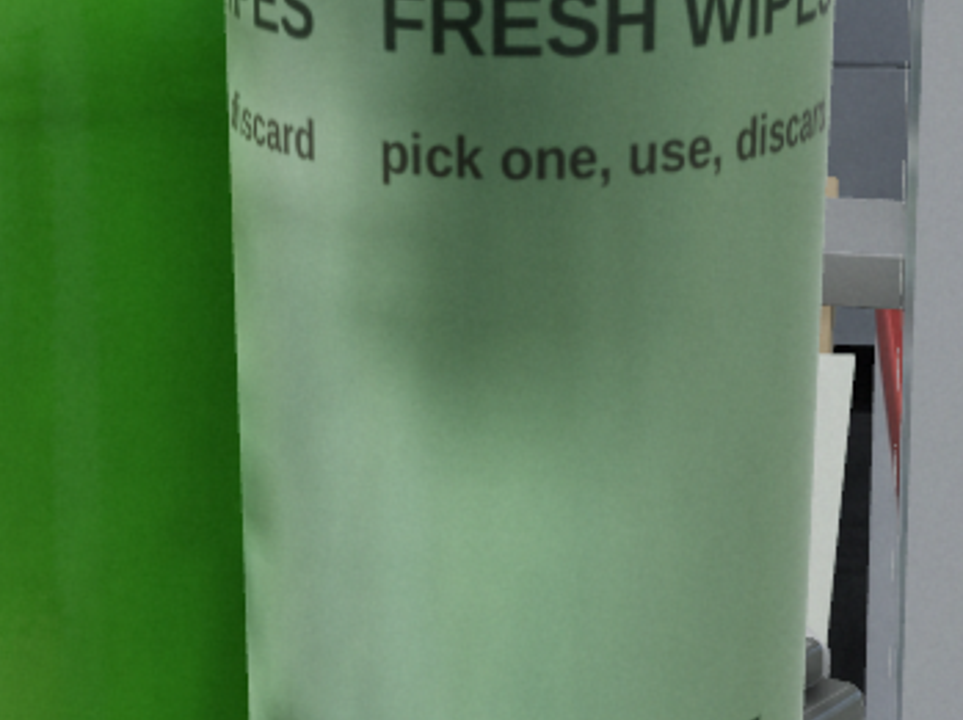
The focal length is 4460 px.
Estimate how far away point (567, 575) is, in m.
0.472
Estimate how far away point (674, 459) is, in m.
0.471
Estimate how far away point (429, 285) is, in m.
0.465
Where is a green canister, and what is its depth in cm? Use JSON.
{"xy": [470, 307], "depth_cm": 46.4}
